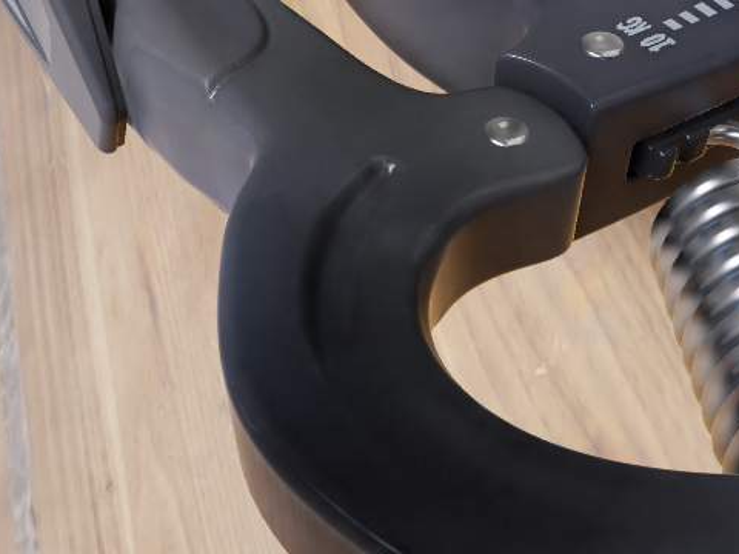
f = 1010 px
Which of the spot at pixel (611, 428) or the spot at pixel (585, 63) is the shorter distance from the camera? the spot at pixel (585, 63)
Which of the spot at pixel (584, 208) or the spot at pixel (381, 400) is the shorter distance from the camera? the spot at pixel (381, 400)
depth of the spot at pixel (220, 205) 11.0 centimetres
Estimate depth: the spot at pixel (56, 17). 10.7 centimetres
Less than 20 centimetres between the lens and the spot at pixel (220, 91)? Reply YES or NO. YES
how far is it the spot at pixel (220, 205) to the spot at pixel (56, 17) 2.7 centimetres
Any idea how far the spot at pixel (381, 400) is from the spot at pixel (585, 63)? 4.4 centimetres
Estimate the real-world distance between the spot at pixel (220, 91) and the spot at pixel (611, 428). 19.4 centimetres
